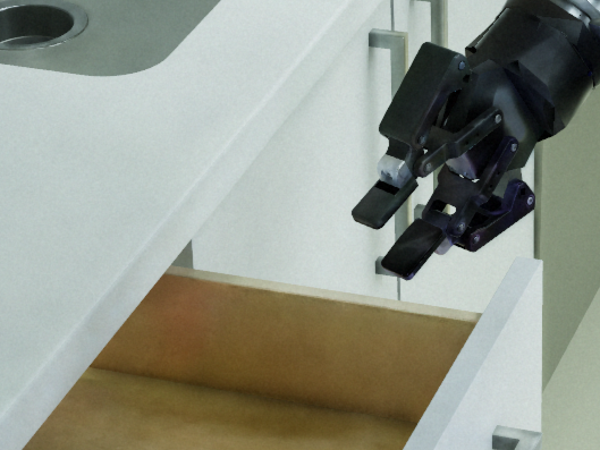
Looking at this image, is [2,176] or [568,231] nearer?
[2,176]

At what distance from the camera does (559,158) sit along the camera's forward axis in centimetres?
293.3

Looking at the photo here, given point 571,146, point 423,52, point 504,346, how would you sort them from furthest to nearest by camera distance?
point 571,146 → point 504,346 → point 423,52

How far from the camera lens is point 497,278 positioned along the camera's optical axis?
2782mm

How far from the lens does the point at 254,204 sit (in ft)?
6.75

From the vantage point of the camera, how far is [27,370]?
165.8 centimetres

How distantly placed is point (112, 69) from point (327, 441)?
593 mm

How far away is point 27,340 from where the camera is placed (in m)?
1.69

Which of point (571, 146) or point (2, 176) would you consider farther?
point (571, 146)

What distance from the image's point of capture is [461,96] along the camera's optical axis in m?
1.53

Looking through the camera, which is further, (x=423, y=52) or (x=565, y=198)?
(x=565, y=198)

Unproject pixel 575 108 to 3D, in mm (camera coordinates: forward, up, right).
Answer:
(1566, 68, 161)

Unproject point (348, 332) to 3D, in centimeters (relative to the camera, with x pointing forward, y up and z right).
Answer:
(187.2, -7.5, 3.4)

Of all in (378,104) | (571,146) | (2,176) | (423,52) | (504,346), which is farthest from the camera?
(571,146)

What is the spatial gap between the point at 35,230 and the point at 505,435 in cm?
34.5

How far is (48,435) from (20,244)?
0.17m

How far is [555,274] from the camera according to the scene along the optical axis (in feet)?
9.85

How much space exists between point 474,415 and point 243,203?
1.226 feet

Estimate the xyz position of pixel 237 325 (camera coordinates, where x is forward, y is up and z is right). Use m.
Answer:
(1.904, -0.072, -0.044)

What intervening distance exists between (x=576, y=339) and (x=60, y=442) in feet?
4.81

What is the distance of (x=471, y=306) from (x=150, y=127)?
821 millimetres

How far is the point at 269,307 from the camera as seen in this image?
1.89 metres

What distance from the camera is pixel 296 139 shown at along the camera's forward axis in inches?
83.82
